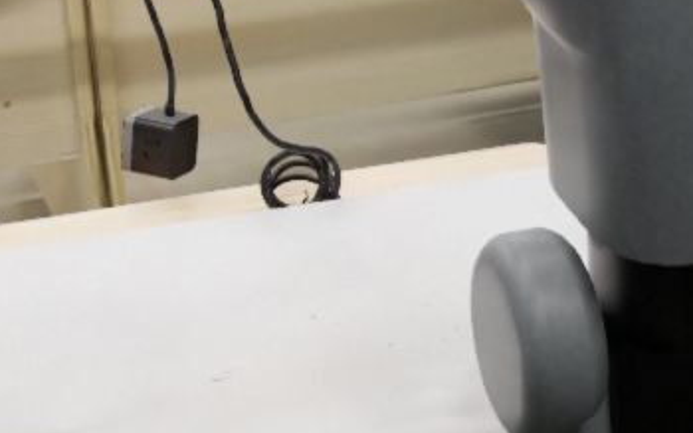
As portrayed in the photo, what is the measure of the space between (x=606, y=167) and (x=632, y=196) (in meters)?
0.02

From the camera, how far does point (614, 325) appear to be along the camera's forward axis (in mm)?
1488

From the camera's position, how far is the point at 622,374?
1.45m

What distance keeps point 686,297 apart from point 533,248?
0.10 meters

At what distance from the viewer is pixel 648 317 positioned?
1448 millimetres

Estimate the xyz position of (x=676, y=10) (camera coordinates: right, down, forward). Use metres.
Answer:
(0.185, -0.116, 1.294)

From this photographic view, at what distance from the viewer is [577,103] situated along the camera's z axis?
139.0 cm

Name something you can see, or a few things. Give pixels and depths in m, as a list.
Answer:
- black cube power strip [167,147]: 2.261 m

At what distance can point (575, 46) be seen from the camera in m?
1.34

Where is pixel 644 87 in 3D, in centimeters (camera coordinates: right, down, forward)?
(17.2, -7.4, 132.6)

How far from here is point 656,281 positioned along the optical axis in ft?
4.71

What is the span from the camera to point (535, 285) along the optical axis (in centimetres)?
143.8

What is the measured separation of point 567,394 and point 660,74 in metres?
0.23

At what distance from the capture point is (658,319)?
144.5 cm

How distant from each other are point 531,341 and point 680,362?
9.8 centimetres
